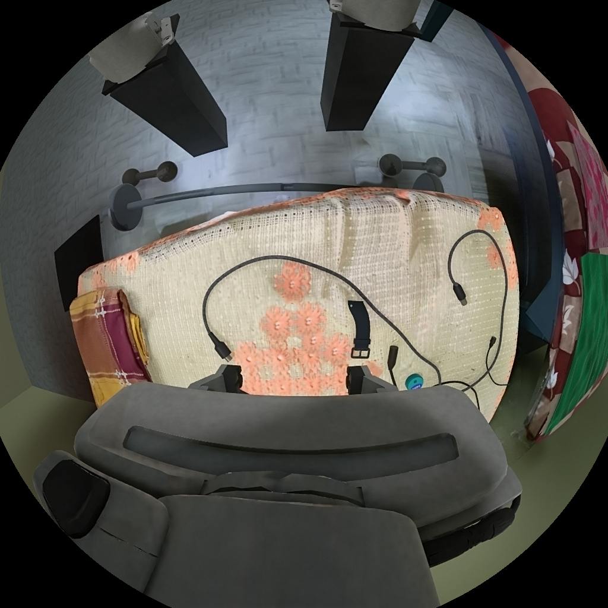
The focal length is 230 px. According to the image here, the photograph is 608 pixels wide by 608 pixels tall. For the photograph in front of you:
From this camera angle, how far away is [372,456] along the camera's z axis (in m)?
0.07

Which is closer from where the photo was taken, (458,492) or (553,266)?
(458,492)

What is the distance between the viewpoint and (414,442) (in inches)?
2.95

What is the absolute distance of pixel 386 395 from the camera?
10.7 cm

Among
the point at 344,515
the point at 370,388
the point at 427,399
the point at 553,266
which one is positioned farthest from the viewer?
the point at 553,266

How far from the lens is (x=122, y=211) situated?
58.5 cm

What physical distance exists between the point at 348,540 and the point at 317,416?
2.71 inches

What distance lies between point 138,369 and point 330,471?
0.38 metres

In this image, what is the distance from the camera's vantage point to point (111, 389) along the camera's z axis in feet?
1.04

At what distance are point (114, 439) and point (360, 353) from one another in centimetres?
30.8

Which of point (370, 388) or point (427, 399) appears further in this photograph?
point (370, 388)

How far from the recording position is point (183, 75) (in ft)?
0.93

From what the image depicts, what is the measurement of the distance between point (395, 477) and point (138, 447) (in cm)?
10.2

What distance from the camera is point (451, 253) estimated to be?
0.28 metres

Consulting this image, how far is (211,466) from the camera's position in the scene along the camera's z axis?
65 millimetres

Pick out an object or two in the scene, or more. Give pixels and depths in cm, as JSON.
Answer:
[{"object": "dark dumbbell", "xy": [387, 167], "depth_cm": 63.2}, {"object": "folded checked cloth", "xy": [116, 344], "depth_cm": 29.6}, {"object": "long grey braided cable", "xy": [221, 348], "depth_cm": 30.7}, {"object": "barbell", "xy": [126, 195], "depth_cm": 58.8}]

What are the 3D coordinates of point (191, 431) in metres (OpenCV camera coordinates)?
(-0.048, 0.055, 0.079)

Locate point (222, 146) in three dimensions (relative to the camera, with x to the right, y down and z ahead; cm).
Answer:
(-29.3, -56.7, 65.4)
